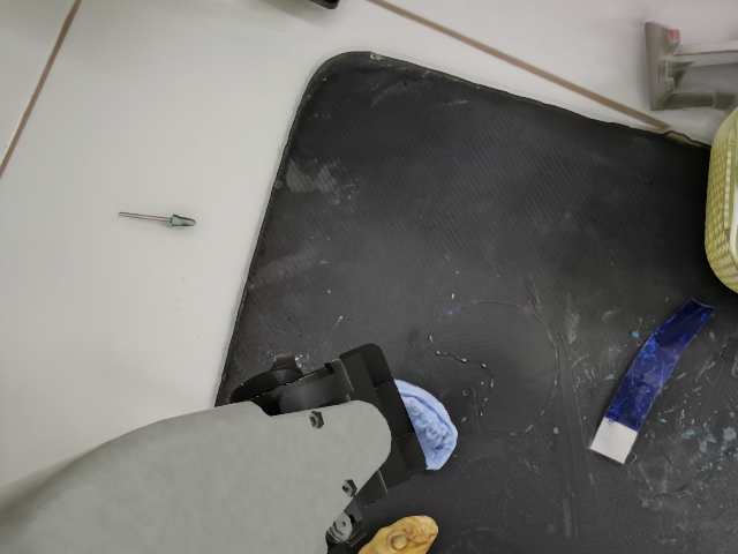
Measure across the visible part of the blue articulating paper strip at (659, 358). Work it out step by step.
Physical span ≈ 10.1 cm
Opposite edges: (603, 455), (695, 299)
Span in pixels = √((695 - 603)² + (455 - 299)²) = 181 px
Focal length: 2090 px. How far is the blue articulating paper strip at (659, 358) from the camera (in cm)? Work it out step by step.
Distance from the camera = focal length · physical span / span in pixels = 2090 · 10.1 / 181 = 116.6 cm
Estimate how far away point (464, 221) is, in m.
1.160
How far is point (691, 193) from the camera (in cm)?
117.1
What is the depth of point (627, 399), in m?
1.154
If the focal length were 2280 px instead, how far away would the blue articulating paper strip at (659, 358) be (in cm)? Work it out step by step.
Distance from the camera = focal length · physical span / span in pixels = 2280 · 10.1 / 181 = 127.2 cm
